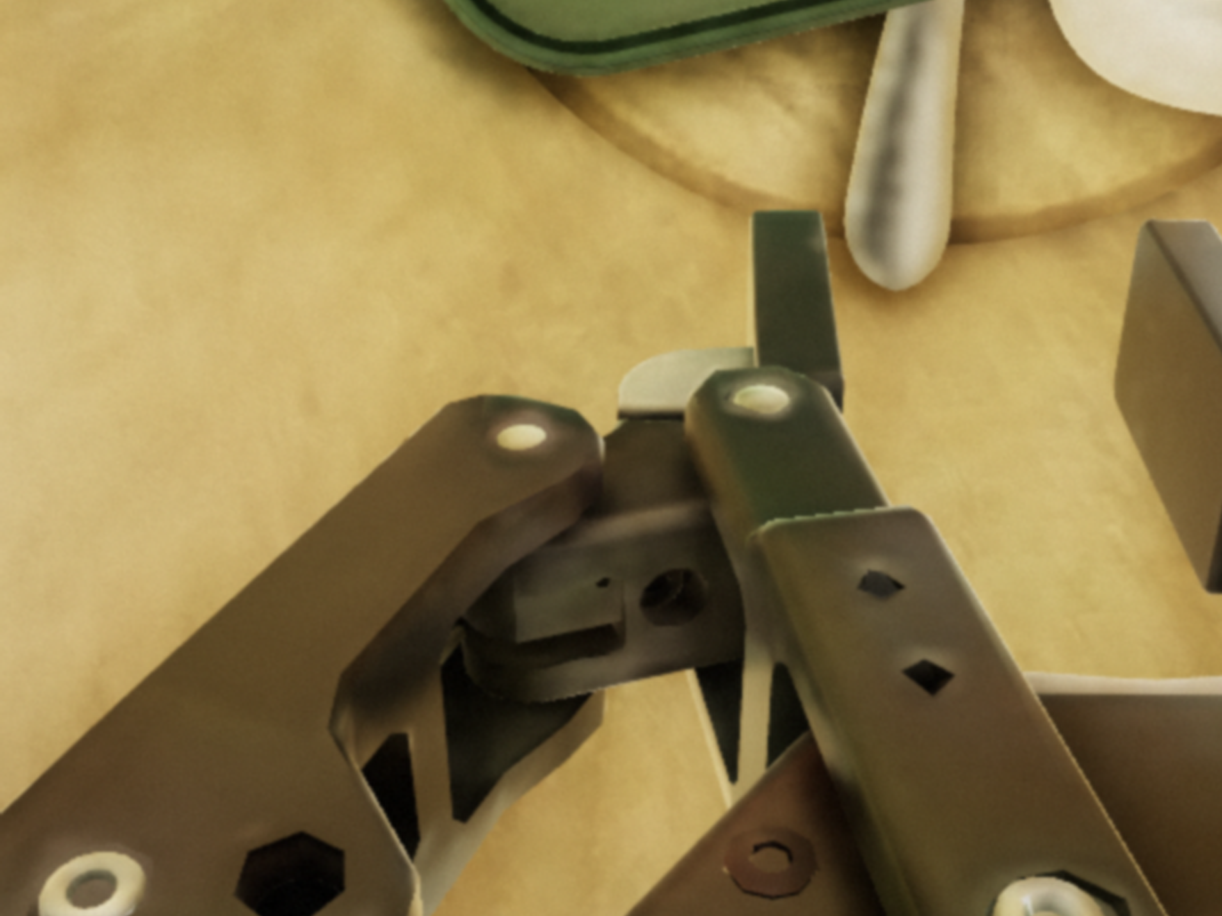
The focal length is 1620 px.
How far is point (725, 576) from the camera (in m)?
0.126
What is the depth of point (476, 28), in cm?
21.3
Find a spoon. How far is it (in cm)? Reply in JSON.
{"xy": [914, 42], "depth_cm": 21.8}
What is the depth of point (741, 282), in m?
0.230
